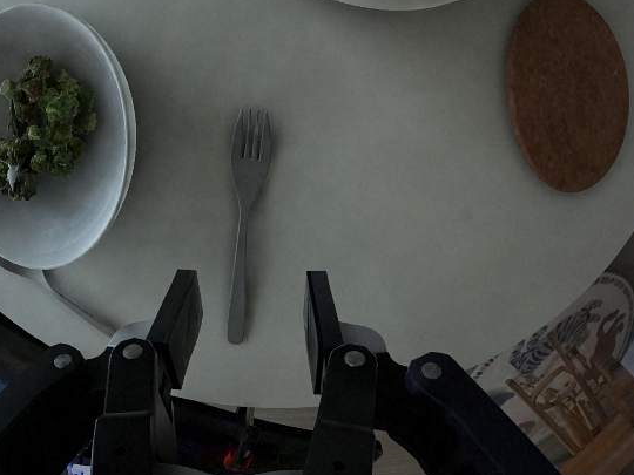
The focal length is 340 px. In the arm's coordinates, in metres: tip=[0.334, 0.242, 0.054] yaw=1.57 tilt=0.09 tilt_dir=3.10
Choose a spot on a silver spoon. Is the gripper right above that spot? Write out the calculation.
Silver spoon: pixel (90, 319)
Spot straight below the gripper: (263, 196)
Offset right in the image ≈ -0.158 m
Offset up in the image ≈ -0.109 m
Image right, in the arm's axes = (cos(yaw), sin(yaw)) = (cos(1.57), sin(1.57)) = (0.001, 1.000)
Image up, in the arm's axes = (-sin(yaw), cos(yaw)) = (-1.000, 0.001)
Move = offset right × image right + offset up × image up = -0.158 × (0.001, 1.000) + (-0.109) × (-1.000, 0.001) = (0.109, -0.158) m
Goal = tip + move = (0.334, 0.242) + (0.109, -0.158) = (0.443, 0.084) m
Distance to move = √(0.109² + (-0.158)²) = 0.192 m
Lined up (within 0.02 m)? 0.192 ≥ 0.02, so no
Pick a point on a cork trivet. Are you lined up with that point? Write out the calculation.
Cork trivet: pixel (559, 133)
Spot straight below the gripper: (263, 196)
Offset right in the image ≈ 0.249 m
Offset up in the image ≈ 0.062 m
Image right, in the arm's axes = (cos(yaw), sin(yaw)) = (cos(1.57), sin(1.57)) = (0.001, 1.000)
Image up, in the arm's axes = (-sin(yaw), cos(yaw)) = (-1.000, 0.001)
Move = offset right × image right + offset up × image up = 0.249 × (0.001, 1.000) + 0.062 × (-1.000, 0.001) = (-0.062, 0.249) m
Goal = tip + move = (0.334, 0.242) + (-0.062, 0.249) = (0.272, 0.491) m
Distance to move = √((-0.062)² + 0.249²) = 0.257 m
Lined up (within 0.02 m)? 0.257 ≥ 0.02, so no
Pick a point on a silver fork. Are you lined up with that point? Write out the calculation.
Silver fork: pixel (257, 169)
Spot straight below the gripper: (263, 196)
Offset right in the image ≈ -0.004 m
Offset up in the image ≈ 0.020 m
Image right, in the arm's axes = (cos(yaw), sin(yaw)) = (cos(1.57), sin(1.57)) = (0.001, 1.000)
Image up, in the arm's axes = (-sin(yaw), cos(yaw)) = (-1.000, 0.001)
Move = offset right × image right + offset up × image up = -0.004 × (0.001, 1.000) + 0.020 × (-1.000, 0.001) = (-0.020, -0.004) m
Goal = tip + move = (0.334, 0.242) + (-0.020, -0.004) = (0.314, 0.238) m
Distance to move = √((-0.020)² + (-0.004)²) = 0.02040 m
Lined up (within 0.02 m)? 0.02040 ≥ 0.02, so no
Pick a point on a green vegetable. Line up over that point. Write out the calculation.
Green vegetable: pixel (8, 171)
Spot straight below the gripper: (263, 196)
Offset right in the image ≈ -0.182 m
Offset up in the image ≈ 0.034 m
Image right, in the arm's axes = (cos(yaw), sin(yaw)) = (cos(1.57), sin(1.57)) = (0.001, 1.000)
Image up, in the arm's axes = (-sin(yaw), cos(yaw)) = (-1.000, 0.001)
Move = offset right × image right + offset up × image up = -0.182 × (0.001, 1.000) + 0.034 × (-1.000, 0.001) = (-0.034, -0.182) m
Goal = tip + move = (0.334, 0.242) + (-0.034, -0.182) = (0.300, 0.060) m
Distance to move = √((-0.034)² + (-0.182)²) = 0.185 m
Lined up already (within 0.02 m)? 0.185 ≥ 0.02, so no
